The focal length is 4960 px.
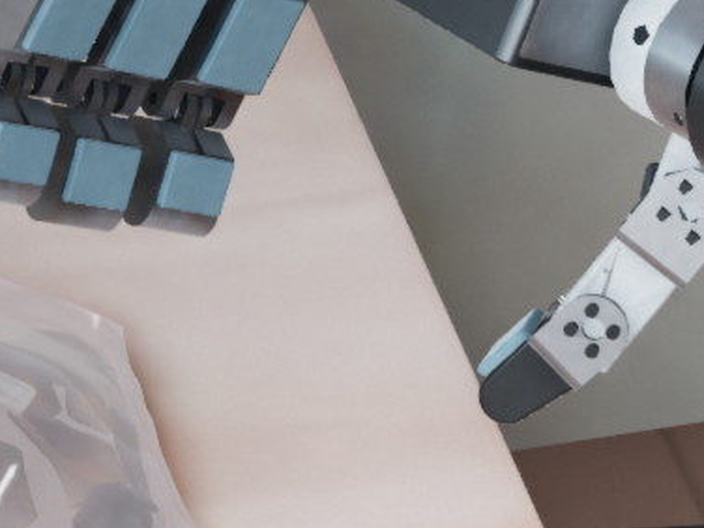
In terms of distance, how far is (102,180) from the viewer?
1.361 m

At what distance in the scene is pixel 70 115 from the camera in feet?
4.459

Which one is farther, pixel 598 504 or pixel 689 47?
pixel 598 504

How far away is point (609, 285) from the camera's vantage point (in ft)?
4.310

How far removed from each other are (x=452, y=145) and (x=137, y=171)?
1.135m

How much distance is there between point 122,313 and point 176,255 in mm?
39

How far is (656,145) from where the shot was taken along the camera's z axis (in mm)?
2550

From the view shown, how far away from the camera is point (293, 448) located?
1.642 metres

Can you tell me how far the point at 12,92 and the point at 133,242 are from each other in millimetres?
397

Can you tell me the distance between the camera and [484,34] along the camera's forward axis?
3.914 ft

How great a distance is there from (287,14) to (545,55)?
0.632 ft

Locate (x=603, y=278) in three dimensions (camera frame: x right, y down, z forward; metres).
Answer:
(0.067, 0.004, 1.314)

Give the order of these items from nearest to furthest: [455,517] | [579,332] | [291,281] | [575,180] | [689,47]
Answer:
[689,47] → [579,332] → [455,517] → [291,281] → [575,180]

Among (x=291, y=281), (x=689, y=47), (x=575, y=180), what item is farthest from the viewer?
(x=575, y=180)

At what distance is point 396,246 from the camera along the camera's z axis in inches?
68.47

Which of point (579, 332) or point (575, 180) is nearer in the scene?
point (579, 332)

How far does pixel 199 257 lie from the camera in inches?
68.10

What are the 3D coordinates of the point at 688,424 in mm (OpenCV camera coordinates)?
(181, 86, 2666)

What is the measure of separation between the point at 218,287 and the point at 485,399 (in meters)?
0.390

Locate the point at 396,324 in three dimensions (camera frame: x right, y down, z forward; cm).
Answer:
(1.5, 2.1, 170.1)

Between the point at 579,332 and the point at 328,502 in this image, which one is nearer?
the point at 579,332

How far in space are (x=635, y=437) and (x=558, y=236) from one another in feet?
0.477

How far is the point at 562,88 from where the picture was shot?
2513mm
